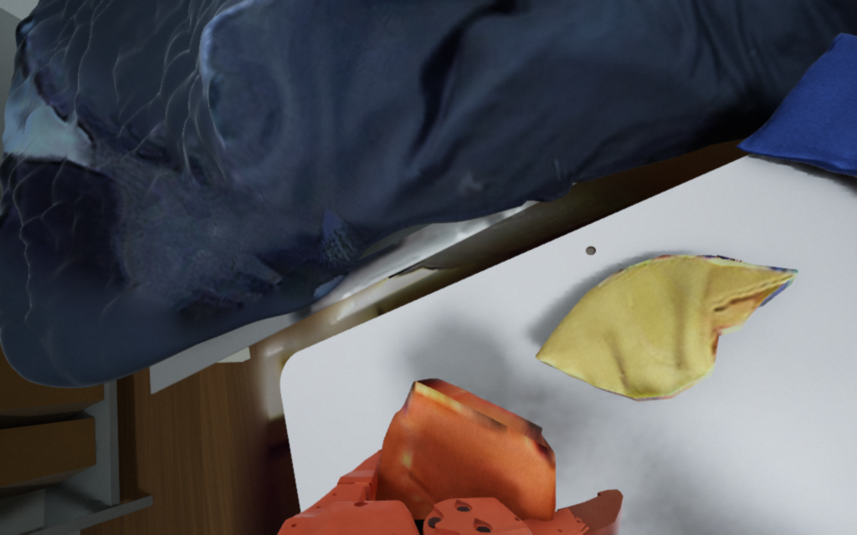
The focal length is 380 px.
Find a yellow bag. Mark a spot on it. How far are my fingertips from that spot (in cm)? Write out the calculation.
Where the fingertips would meet: pixel (416, 455), depth ≈ 19.0 cm
Yellow bag: pixel (606, 338), depth ≈ 22.1 cm
Ahead = object depth − fingertip depth = 22.1 − 19.0 = 3.1 cm
Right of the fingertips ≈ 10.9 cm
Down from the fingertips ≈ -5.3 cm
Total distance = √(ahead² + right² + down²) = √(3.1² + 10.9² + (-5.3)²) = 12.5 cm
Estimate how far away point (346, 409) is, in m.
0.348
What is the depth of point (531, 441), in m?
0.139
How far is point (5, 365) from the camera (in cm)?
106.9
